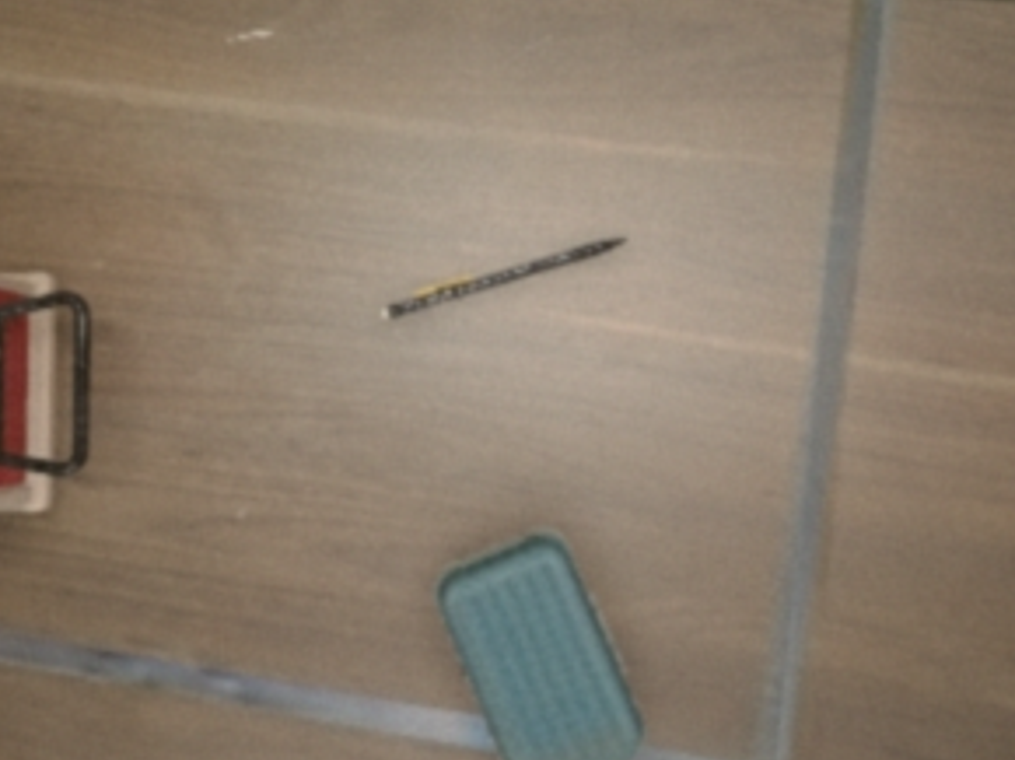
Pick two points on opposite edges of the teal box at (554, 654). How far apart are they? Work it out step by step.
Real size ≈ 7.6 cm
Endpoints: (472, 689), (608, 633)
Size in the image = √((608 - 472)² + (689 - 633)²) = 147 px
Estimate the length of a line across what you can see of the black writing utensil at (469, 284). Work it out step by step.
Real size ≈ 14.7 cm
Endpoints: (381, 312), (621, 238)
Size in the image = √((621 - 381)² + (312 - 238)²) = 251 px
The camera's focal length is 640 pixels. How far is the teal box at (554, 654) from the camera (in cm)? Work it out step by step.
Depth = focal length · real size / size in the image = 640 · 7.6 / 147 = 33.1 cm
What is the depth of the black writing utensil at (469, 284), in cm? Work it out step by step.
Depth = focal length · real size / size in the image = 640 · 14.7 / 251 = 37.5 cm
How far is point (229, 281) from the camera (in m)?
0.40
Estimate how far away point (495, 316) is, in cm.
38.5
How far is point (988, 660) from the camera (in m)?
0.35
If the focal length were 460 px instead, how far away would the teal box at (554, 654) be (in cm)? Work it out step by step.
Depth = focal length · real size / size in the image = 460 · 7.6 / 147 = 23.8 cm
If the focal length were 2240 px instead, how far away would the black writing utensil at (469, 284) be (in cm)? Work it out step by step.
Depth = focal length · real size / size in the image = 2240 · 14.7 / 251 = 131.2 cm
